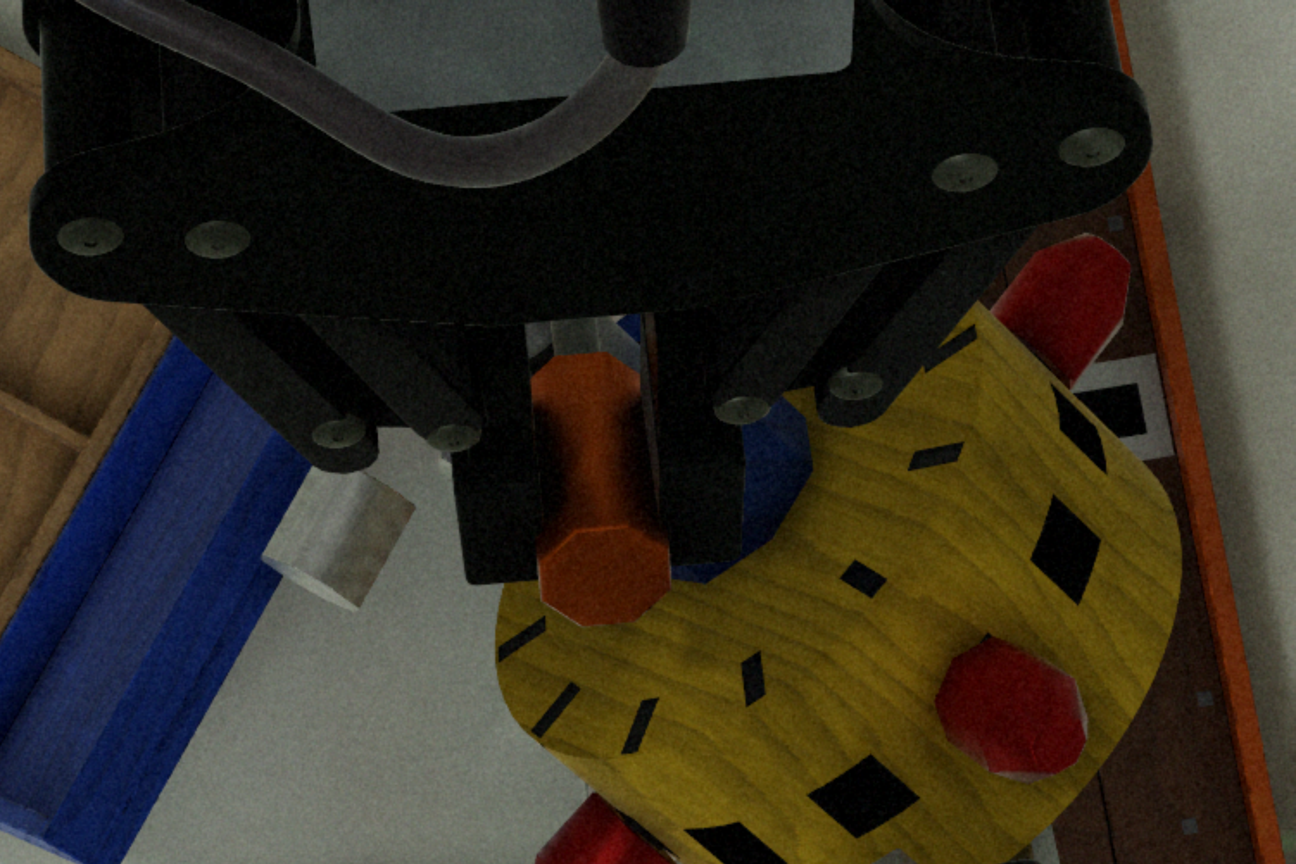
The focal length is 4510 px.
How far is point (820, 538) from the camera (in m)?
0.475
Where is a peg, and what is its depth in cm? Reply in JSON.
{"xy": [1031, 716], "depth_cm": 45.7}
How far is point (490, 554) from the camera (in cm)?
41.3
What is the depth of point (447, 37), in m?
0.340
